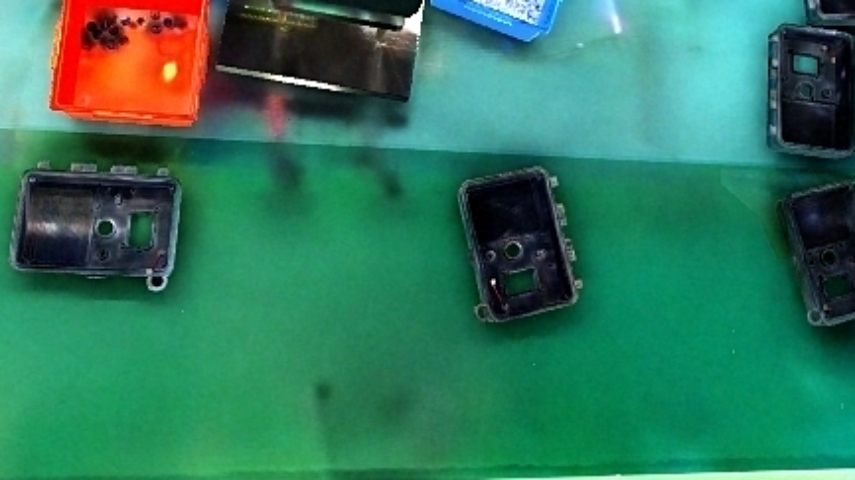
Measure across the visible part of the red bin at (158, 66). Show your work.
Actual size ≈ 13.2 cm
Opposite edges: (55, 41), (207, 56)
Apparent size = sqrt((207 - 55)^2 + (56 - 41)^2) = 153 px
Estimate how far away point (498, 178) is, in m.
1.177
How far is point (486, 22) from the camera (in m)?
1.234
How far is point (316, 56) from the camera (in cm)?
117.6
